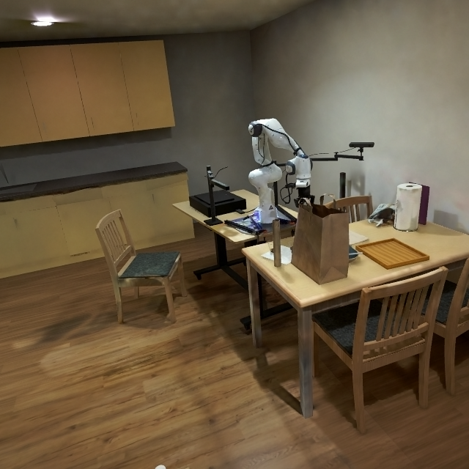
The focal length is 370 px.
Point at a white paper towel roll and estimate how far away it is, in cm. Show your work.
Pixel: (412, 191)
Edges: (405, 230), (410, 183)
Apparent size = sqrt((410 - 405)^2 + (230 - 183)^2) = 47 px
Physical size: about 31.3 cm
Depth = focal length * physical size / apparent size = 370 * 31.3 / 47 = 246.4 cm
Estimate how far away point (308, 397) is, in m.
2.024
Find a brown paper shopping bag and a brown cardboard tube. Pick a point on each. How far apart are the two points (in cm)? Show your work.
Brown paper shopping bag: at (325, 256), depth: about 187.7 cm
Brown cardboard tube: at (275, 236), depth: about 206.7 cm
Difference in the image plane: about 25.7 cm
Depth difference = 206.7 - 187.7 = 19.0 cm
Distance = sqrt(difference in the image plane^2 + depth difference^2) = sqrt(25.7^2 + 19.0^2) = 32.0 cm
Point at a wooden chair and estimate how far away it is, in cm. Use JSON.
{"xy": [354, 326], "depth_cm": 208.5}
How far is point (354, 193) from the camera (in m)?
3.426
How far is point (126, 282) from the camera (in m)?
2.950
